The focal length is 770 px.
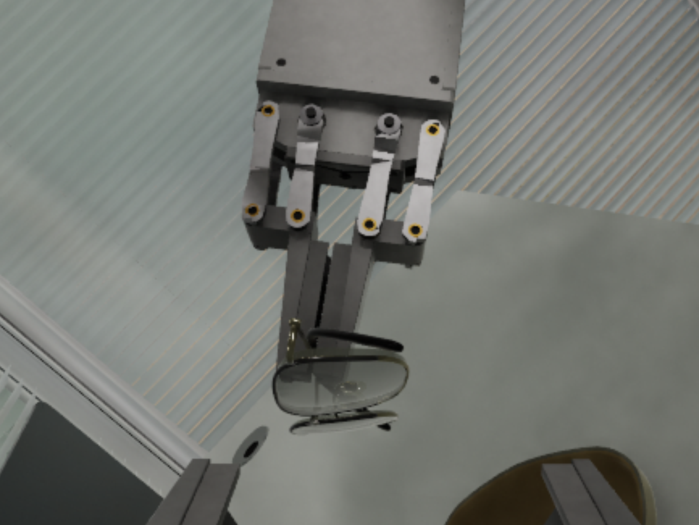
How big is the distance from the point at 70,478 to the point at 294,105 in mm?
608

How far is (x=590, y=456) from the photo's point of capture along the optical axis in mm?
497

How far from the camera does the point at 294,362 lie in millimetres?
250

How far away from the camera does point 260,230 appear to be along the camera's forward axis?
32.8cm

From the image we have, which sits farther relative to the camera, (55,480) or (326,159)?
(55,480)

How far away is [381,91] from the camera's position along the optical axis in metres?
0.338

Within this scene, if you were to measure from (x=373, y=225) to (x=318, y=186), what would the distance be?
0.049 m

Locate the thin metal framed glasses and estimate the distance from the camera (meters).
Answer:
(368,382), 0.269 meters

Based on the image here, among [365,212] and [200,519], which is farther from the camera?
[365,212]

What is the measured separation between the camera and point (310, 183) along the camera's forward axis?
0.326 meters

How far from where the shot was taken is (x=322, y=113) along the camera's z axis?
337 mm

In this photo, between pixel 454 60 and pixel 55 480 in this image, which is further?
pixel 55 480

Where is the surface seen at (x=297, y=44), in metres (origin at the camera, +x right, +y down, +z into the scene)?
(-0.024, -0.100, 0.347)

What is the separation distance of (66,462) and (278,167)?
599mm

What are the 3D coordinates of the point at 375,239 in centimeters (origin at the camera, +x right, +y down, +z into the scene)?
(1.1, -1.0, 32.2)

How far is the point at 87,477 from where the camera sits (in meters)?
0.848

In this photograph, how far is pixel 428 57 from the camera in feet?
1.126

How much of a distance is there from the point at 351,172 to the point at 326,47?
0.193 feet
